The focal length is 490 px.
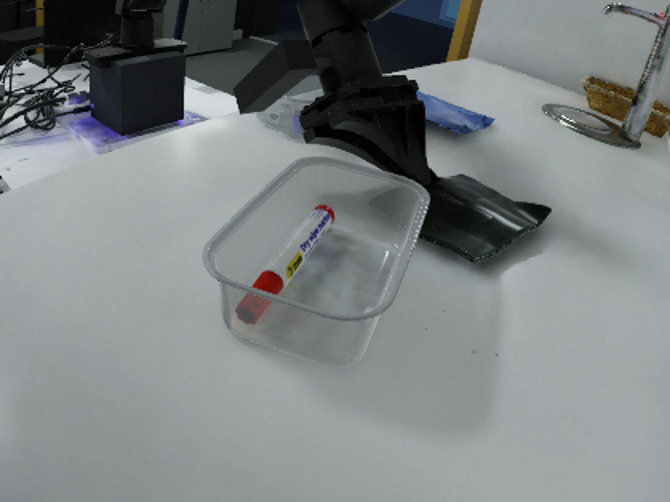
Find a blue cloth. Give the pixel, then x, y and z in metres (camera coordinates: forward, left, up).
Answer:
[450,114], at (0.696, -0.170, 0.206)

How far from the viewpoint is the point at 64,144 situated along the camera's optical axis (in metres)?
0.782

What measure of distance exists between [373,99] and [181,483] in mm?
324

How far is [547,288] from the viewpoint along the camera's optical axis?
0.364 m

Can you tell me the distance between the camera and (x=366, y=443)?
9.13 inches

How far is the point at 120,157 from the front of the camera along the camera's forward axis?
1.482ft

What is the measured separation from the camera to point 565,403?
0.864 feet

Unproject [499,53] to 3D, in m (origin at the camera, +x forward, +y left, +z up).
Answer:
(1.184, -0.435, 0.537)

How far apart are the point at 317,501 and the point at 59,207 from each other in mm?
314

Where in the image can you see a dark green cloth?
(451,218)

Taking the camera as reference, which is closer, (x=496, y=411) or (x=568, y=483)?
(x=568, y=483)

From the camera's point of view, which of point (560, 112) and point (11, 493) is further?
point (560, 112)

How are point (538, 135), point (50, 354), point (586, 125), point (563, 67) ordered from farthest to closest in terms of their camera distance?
1. point (563, 67)
2. point (586, 125)
3. point (538, 135)
4. point (50, 354)

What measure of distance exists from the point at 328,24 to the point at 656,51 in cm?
68.7

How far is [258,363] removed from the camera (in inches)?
10.54

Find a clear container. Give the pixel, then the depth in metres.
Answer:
[349, 298], 0.323 metres

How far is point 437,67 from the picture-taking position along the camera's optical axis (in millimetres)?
1022

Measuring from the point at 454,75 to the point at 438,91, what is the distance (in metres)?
0.189

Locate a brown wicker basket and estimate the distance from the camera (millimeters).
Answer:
(610, 104), 945 millimeters

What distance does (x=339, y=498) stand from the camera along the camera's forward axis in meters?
0.205

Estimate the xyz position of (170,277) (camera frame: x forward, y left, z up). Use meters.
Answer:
(0.318, 0.112, -0.018)

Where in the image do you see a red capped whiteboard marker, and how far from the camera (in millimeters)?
(288,266), 316 millimeters
